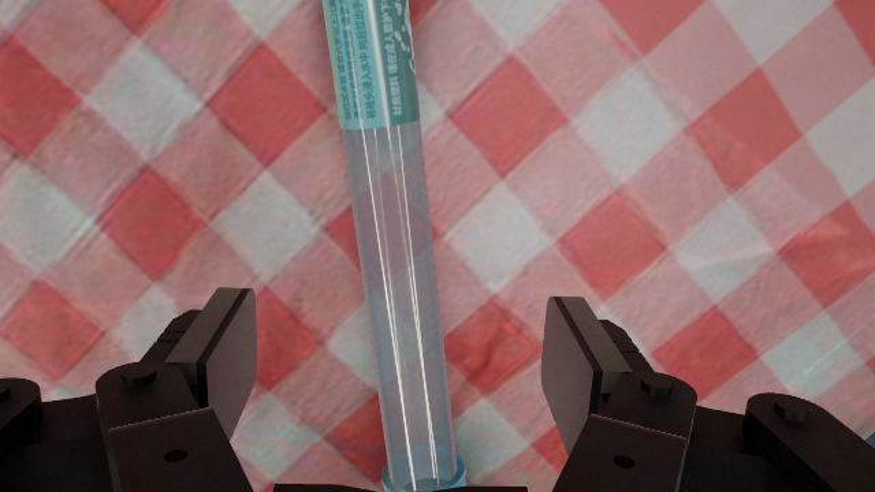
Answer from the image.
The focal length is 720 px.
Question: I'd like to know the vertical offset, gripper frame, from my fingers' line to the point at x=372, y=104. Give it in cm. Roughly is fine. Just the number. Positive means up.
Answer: 4

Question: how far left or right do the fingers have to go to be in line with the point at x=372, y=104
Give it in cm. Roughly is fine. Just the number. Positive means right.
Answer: -1

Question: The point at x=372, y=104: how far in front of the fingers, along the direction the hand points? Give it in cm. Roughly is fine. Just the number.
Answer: 9

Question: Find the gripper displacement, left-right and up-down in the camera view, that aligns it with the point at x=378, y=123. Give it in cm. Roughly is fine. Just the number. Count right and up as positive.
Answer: (-1, 3)

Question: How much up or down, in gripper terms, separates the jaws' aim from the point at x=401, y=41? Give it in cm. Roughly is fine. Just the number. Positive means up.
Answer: 6

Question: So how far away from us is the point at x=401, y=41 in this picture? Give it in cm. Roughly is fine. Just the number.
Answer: 22

